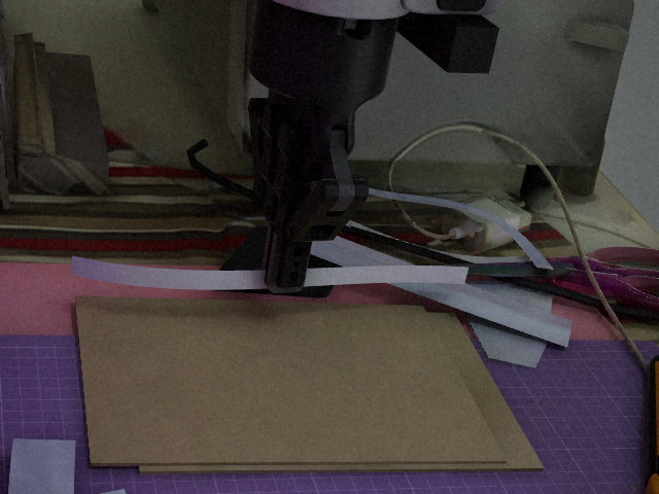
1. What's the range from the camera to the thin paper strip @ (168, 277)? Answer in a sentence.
The thin paper strip @ (168, 277) has a depth from the camera of 72.7 cm.
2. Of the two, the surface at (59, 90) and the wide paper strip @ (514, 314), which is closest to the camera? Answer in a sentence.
In the depth comparison of the surface at (59, 90) and the wide paper strip @ (514, 314), the closer one is the wide paper strip @ (514, 314).
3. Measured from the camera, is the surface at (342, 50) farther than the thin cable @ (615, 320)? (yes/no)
no
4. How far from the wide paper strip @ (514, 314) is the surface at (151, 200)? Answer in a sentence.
The estimated distance from the wide paper strip @ (514, 314) to the surface at (151, 200) is 26.8 cm.
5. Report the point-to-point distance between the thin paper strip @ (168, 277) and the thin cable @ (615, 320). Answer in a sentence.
From the thin paper strip @ (168, 277) to the thin cable @ (615, 320) it is 29.5 cm.
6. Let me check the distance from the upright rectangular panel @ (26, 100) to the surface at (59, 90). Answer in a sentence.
The distance separating the upright rectangular panel @ (26, 100) and the surface at (59, 90) is roughly 5.6 cm.
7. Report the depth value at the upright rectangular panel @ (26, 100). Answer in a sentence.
The estimated depth of the upright rectangular panel @ (26, 100) from the camera is 94.5 cm.
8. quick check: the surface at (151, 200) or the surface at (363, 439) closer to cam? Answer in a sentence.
Depth-wise, of the surface at (151, 200) and the surface at (363, 439), the nearer is the surface at (363, 439).
